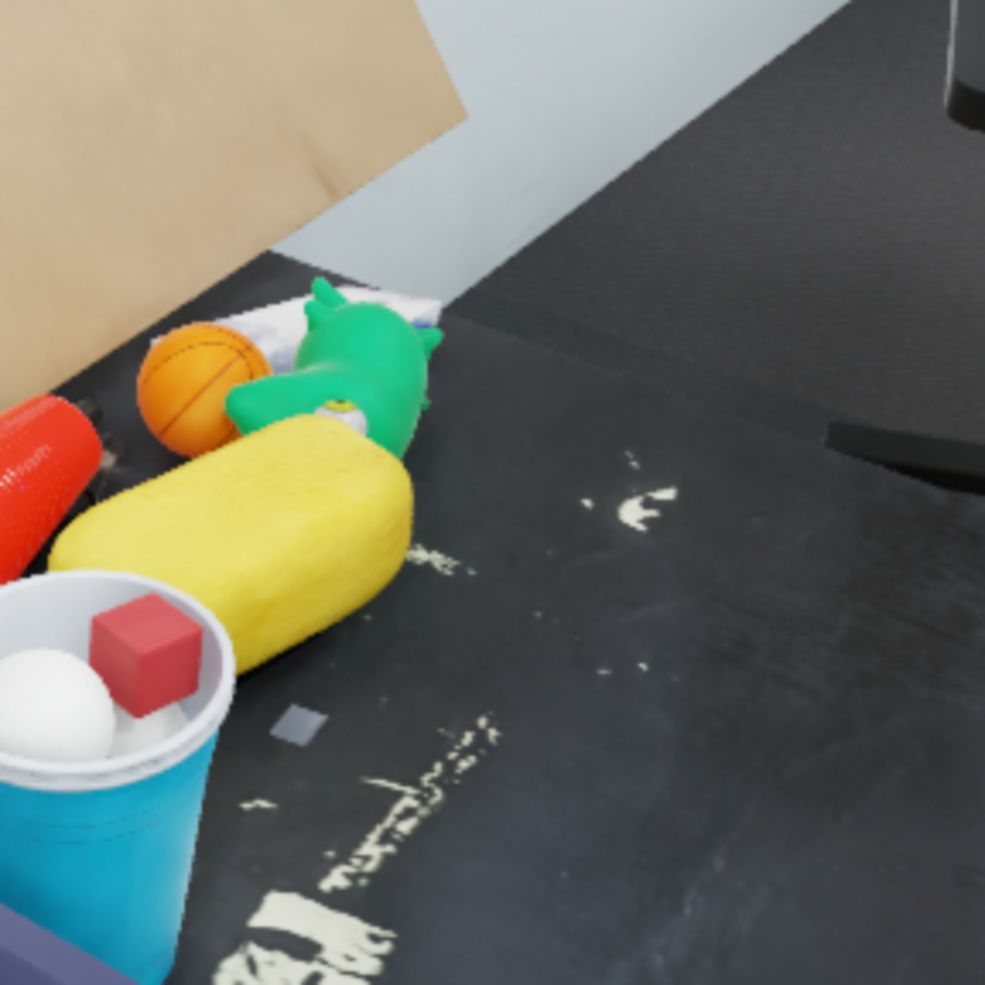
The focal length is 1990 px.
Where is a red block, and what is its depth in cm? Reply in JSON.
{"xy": [159, 675], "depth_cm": 61.3}
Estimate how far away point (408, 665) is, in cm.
80.9
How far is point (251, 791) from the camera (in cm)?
74.2
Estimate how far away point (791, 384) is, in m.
2.456
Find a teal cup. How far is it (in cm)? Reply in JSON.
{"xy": [83, 870], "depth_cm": 59.7}
